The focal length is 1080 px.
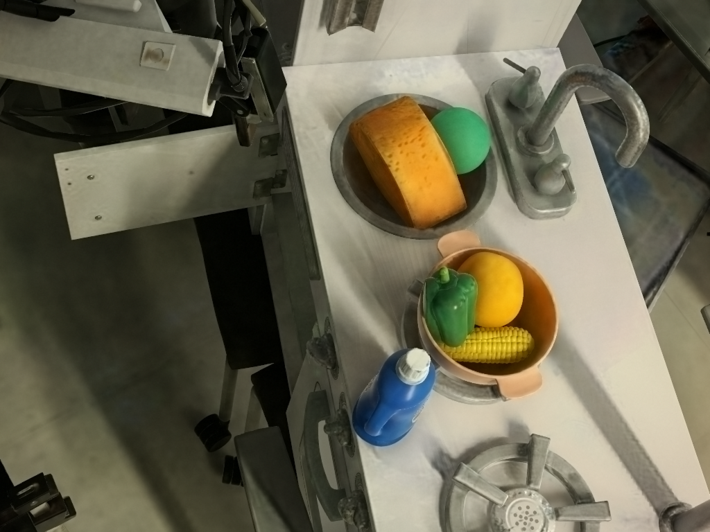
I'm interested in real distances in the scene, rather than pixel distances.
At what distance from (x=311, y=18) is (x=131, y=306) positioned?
97.7 cm

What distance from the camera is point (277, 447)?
115.1 cm

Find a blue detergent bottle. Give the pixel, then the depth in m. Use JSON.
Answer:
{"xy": [376, 410], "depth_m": 0.846}

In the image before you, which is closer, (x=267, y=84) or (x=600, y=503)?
(x=267, y=84)

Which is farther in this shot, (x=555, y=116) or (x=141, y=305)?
(x=141, y=305)

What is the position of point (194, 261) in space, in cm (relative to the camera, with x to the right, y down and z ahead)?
(-28.7, -0.8, 192.7)

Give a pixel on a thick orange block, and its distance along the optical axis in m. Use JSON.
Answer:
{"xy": [414, 147], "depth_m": 0.982}

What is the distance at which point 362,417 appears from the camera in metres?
0.887

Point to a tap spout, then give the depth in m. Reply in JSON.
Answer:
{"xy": [639, 123], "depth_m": 0.930}

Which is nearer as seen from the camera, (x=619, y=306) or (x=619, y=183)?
(x=619, y=306)

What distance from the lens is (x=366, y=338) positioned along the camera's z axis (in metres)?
0.961

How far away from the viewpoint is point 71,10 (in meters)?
0.609

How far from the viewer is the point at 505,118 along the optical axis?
1073mm

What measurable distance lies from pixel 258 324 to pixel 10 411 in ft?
1.906

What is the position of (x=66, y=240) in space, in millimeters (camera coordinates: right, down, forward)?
(-512, -46, 1907)

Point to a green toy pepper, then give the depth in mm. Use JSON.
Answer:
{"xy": [453, 317], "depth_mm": 866}

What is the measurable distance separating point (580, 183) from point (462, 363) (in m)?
0.258

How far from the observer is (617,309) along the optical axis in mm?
1016

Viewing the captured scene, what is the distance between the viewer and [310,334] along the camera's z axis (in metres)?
1.242

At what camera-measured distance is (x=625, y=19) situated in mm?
2314

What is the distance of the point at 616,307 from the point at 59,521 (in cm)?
57.3
